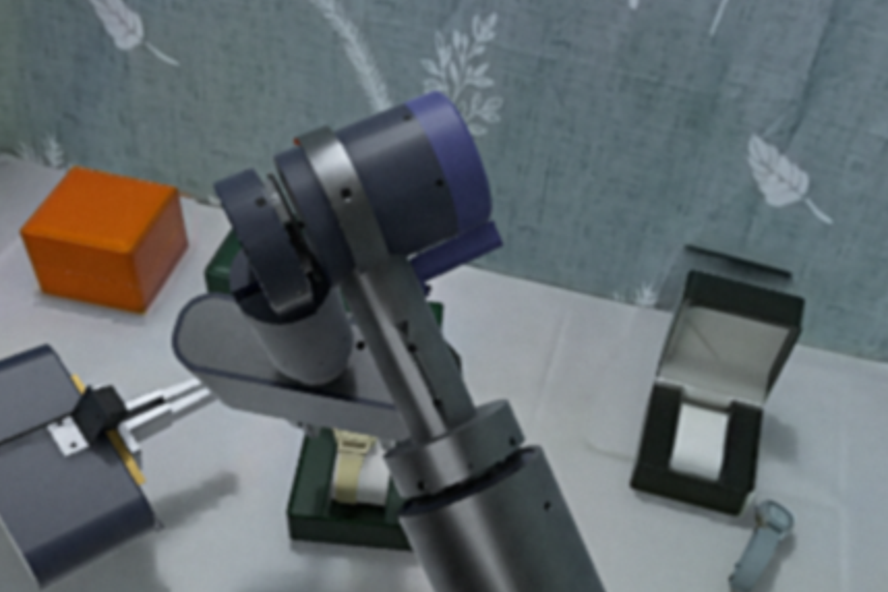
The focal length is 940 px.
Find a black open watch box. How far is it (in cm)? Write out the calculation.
Location: (740, 350)
Edges: (685, 503), (747, 283)
Span in the image = sqrt((747 - 685)^2 + (503 - 283)^2) = 229 px
True span: about 19.5 cm
Distance = focal length * true span / span in the image = 940 * 19.5 / 229 = 80.0 cm
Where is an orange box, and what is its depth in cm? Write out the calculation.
Location: (69, 237)
Edges: (90, 304), (118, 174)
Span in the image = sqrt((118 - 90)^2 + (304 - 174)^2) = 133 px
True span: about 12.5 cm
Distance = focal length * true span / span in the image = 940 * 12.5 / 133 = 88.3 cm
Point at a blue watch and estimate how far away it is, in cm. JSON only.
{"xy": [773, 528], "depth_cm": 78.7}
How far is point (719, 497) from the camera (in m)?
0.804
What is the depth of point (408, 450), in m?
0.397
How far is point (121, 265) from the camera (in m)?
0.832
